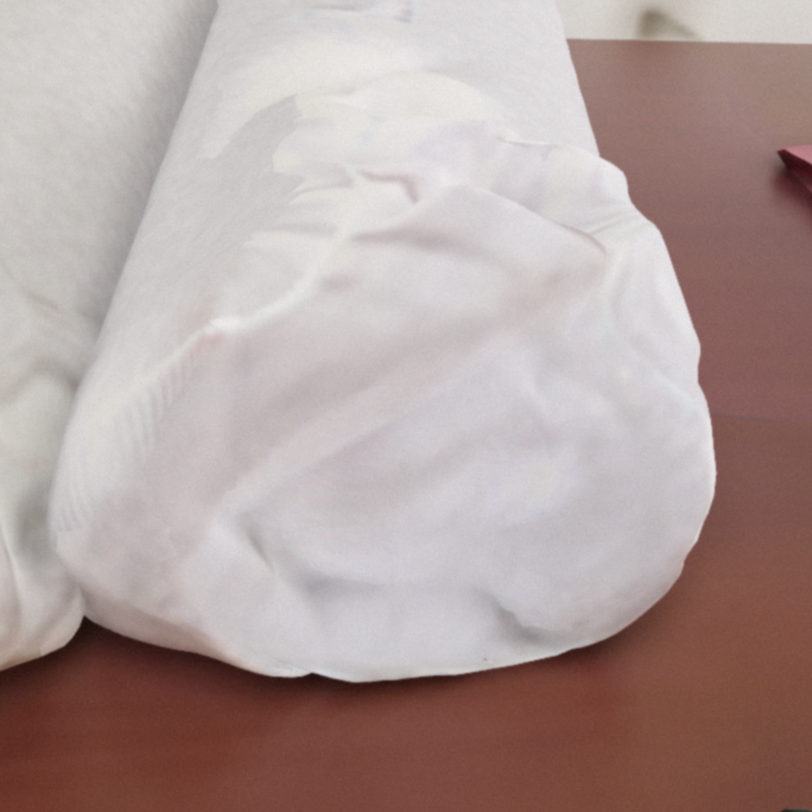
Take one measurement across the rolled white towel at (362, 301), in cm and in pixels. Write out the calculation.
Physical span ≈ 12.9 cm
Edges: (141, 221), (710, 428)
Span in the image = √((710 - 141)² + (428 - 221)²) = 605 px
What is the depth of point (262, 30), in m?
0.296
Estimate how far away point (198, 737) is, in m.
0.220
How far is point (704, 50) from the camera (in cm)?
53.6
